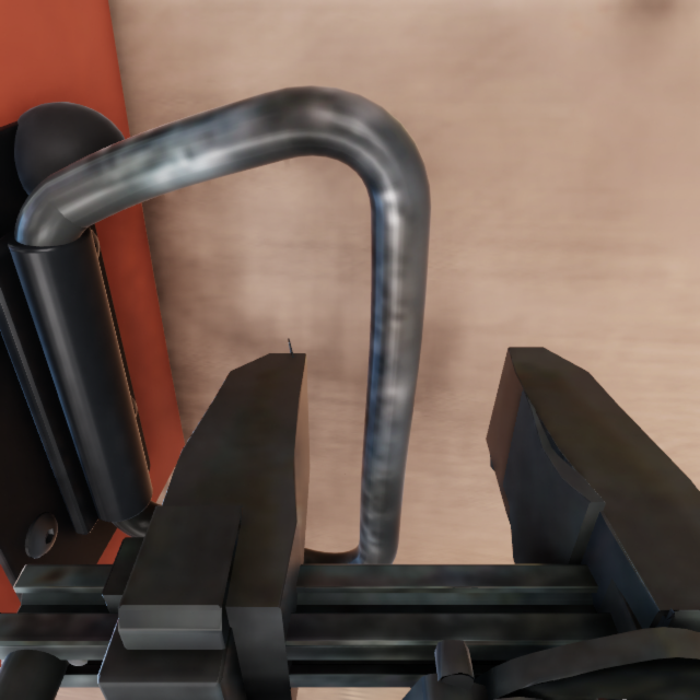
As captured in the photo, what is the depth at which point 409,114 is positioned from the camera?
0.107m

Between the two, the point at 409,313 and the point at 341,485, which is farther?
the point at 341,485

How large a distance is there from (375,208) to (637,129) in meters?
0.061

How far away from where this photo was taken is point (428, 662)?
68mm

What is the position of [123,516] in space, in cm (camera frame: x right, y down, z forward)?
(-4.5, 3.3, 11.1)

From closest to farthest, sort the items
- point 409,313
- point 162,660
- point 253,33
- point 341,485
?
point 162,660
point 409,313
point 253,33
point 341,485

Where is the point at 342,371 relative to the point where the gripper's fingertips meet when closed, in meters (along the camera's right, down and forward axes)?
(-0.011, -0.003, 0.040)

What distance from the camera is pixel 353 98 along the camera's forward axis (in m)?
0.067

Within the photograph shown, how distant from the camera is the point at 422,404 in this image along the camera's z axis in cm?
14.7

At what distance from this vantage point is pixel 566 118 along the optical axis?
10.4 cm

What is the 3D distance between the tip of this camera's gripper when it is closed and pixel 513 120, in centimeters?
5.5

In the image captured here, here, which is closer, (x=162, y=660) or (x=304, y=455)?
(x=162, y=660)

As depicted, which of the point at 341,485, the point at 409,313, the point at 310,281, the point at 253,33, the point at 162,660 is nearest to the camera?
the point at 162,660

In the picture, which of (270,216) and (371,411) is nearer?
(371,411)

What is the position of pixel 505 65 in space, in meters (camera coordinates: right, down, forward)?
(0.028, -0.050, 0.101)

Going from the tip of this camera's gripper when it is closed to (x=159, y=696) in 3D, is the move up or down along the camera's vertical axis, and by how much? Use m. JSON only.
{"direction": "down", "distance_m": 0.026}

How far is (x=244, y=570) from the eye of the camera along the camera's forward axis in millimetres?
61

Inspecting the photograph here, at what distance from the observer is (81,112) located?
0.275 ft

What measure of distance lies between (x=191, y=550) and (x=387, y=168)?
0.162ft

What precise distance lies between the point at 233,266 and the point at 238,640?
88 mm

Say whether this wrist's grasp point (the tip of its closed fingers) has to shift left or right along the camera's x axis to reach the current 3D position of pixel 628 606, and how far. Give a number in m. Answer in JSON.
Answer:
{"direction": "right", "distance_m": 0.021}

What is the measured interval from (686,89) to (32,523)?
0.134 meters

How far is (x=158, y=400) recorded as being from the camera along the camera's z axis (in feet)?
0.472

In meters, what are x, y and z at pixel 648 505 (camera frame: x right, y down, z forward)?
(0.035, 0.018, 0.067)

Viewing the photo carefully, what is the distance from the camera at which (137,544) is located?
7.1cm

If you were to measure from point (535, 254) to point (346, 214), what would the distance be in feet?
0.134
